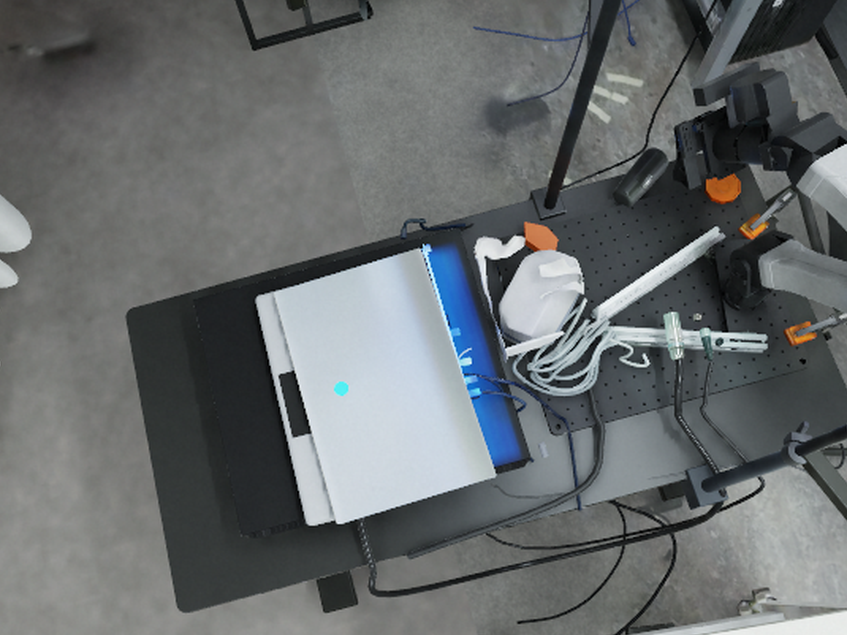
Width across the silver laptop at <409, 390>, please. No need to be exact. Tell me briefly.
I'd say 0.32 metres.
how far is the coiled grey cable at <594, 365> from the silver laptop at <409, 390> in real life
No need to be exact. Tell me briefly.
It's about 0.34 metres.
